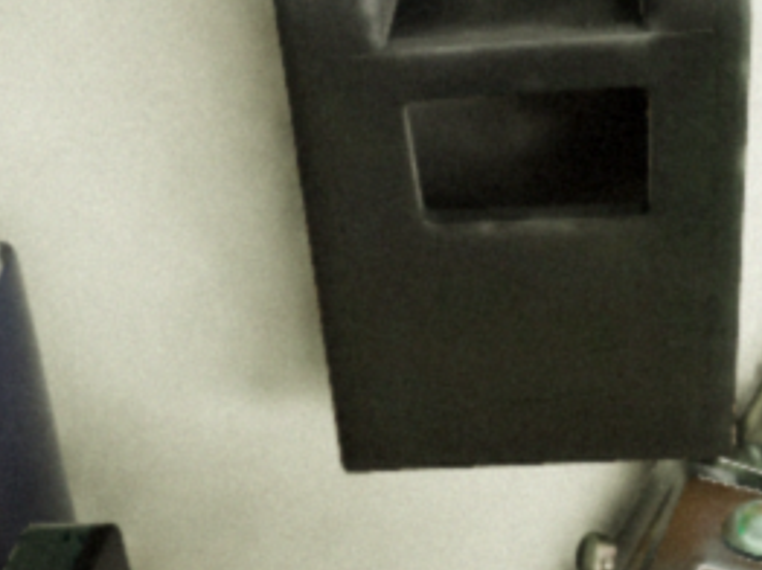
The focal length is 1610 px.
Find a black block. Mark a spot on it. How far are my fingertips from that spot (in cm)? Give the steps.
Where the fingertips would meet: pixel (573, 548), depth ~ 13.5 cm
Black block: pixel (426, 47), depth ~ 15.3 cm
Forward = object depth - fingertip depth = 15.3 - 13.5 = 1.8 cm
Right of the fingertips ~ -1.4 cm
Down from the fingertips ~ -4.5 cm
Distance = sqrt(forward**2 + right**2 + down**2) = sqrt(1.8**2 + (-1.4)**2 + (-4.5)**2) = 5.0 cm
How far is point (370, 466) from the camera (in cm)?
18.1
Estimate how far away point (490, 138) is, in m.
0.205
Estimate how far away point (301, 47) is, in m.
0.153
